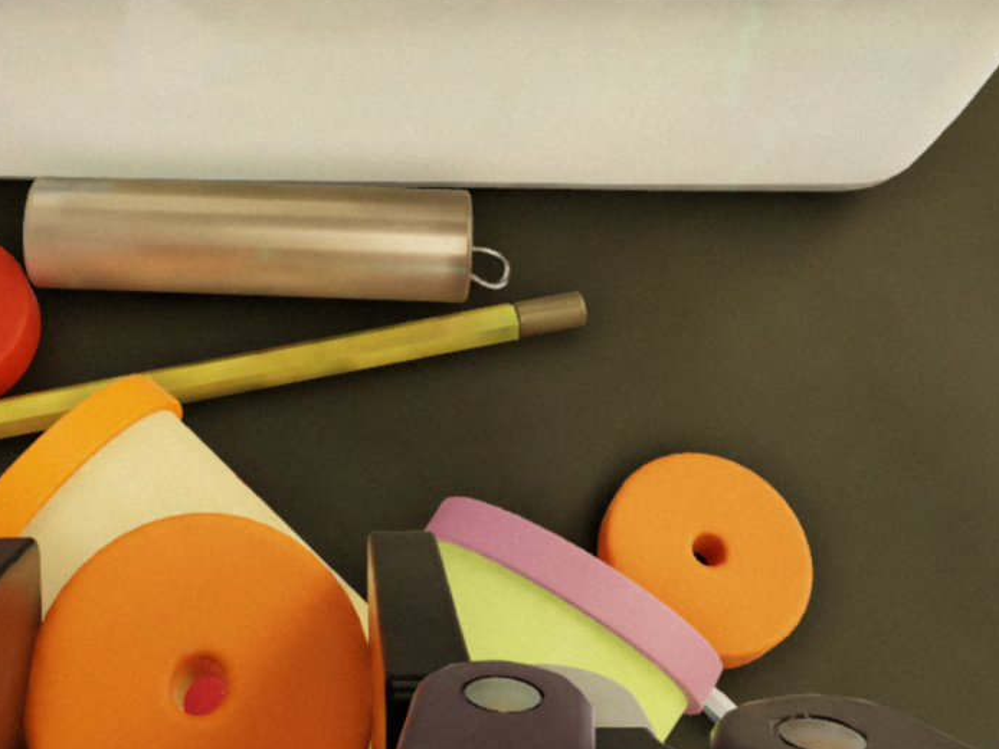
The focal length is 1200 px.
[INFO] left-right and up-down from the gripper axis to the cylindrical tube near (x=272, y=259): right: 0 cm; up: 3 cm
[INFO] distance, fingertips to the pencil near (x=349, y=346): 11 cm
